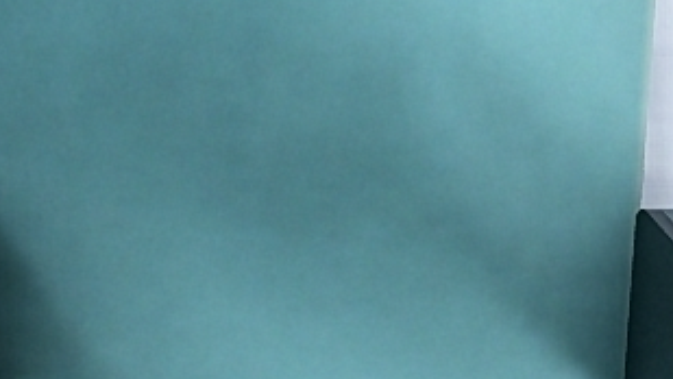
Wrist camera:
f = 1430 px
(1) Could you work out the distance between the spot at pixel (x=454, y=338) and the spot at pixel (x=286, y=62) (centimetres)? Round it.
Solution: Looks like 3 centimetres.
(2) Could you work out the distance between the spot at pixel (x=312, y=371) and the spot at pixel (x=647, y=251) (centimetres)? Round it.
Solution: Looks like 4 centimetres.
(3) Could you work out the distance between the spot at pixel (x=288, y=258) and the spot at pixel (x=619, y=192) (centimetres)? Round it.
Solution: Looks like 3 centimetres.
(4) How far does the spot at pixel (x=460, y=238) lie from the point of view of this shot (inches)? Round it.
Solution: Depth: 6 inches.
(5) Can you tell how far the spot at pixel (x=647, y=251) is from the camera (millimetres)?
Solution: 139 millimetres, roughly.
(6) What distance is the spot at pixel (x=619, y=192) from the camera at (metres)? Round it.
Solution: 0.14 metres.
